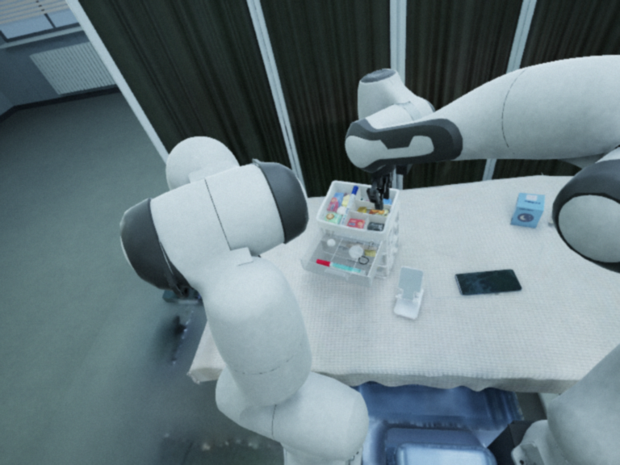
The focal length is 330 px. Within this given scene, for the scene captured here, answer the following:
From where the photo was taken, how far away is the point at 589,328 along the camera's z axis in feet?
2.724

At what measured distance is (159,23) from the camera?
103.4cm

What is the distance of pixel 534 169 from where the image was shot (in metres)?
1.629

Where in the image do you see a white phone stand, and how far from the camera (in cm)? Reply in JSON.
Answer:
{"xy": [408, 287], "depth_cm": 92.6}

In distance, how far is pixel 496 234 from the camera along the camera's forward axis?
3.541ft

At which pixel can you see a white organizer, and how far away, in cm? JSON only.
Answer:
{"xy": [389, 242], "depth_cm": 97.0}

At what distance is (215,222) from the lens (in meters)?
0.347

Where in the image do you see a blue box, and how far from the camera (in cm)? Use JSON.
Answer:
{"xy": [525, 207], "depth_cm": 102.5}

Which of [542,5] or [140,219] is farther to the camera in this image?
[542,5]

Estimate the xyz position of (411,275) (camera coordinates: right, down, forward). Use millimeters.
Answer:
(282, 120, 917)

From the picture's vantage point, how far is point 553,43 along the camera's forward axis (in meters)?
1.279

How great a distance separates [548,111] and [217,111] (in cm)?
116.8

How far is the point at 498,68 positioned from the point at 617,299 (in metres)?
1.051

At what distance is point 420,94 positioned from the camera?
57.76 inches

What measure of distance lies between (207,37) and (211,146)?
912mm

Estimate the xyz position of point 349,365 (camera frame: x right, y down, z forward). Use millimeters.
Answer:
(105, 358, 886)

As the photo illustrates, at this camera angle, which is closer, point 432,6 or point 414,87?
point 432,6

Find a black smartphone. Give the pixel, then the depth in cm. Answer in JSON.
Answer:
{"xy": [497, 278], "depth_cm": 96.4}

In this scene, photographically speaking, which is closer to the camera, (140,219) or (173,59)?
(140,219)

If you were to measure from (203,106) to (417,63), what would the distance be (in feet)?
2.913

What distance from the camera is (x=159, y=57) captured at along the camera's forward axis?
1085 mm
